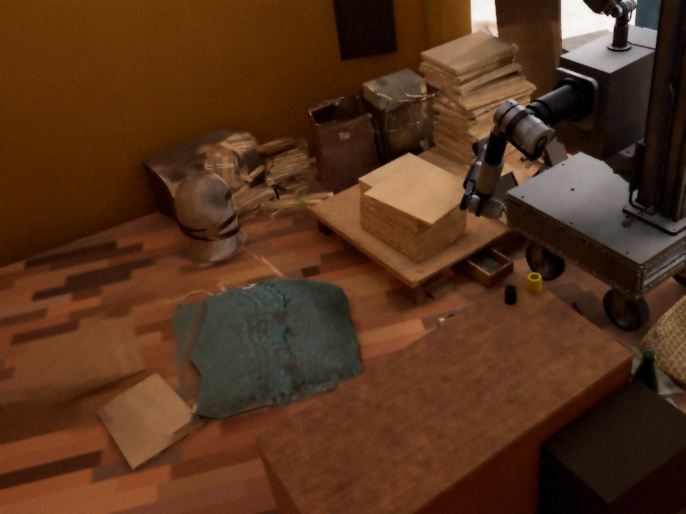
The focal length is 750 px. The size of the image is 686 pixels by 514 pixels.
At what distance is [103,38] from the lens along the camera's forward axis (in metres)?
2.913

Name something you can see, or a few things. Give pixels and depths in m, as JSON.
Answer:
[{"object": "rounded container", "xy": [213, 215], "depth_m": 2.916}, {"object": "wooden board", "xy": [480, 52], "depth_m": 3.094}, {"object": "teal mat", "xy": [311, 335], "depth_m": 2.544}]

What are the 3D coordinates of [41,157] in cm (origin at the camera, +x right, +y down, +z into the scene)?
(-122.6, -40.5, 304.5)

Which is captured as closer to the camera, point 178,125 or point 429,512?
point 429,512

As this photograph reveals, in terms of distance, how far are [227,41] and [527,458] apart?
214.2 cm

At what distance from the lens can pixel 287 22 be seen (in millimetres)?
3195

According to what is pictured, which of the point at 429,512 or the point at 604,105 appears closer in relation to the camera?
the point at 429,512

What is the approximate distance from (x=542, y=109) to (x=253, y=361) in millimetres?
1205

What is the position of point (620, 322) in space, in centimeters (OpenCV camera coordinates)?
(90.1, 21.3, 243.4)

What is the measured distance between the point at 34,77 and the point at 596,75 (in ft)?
6.745

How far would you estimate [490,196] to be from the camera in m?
2.334

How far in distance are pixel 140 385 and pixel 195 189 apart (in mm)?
791

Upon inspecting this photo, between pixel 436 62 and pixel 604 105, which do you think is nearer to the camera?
pixel 604 105

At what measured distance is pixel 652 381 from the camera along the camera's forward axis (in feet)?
6.303

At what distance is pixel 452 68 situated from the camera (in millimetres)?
3008

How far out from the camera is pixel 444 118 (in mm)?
3142

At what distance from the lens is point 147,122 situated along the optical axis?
10.388ft

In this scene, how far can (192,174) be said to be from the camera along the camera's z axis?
116.12 inches
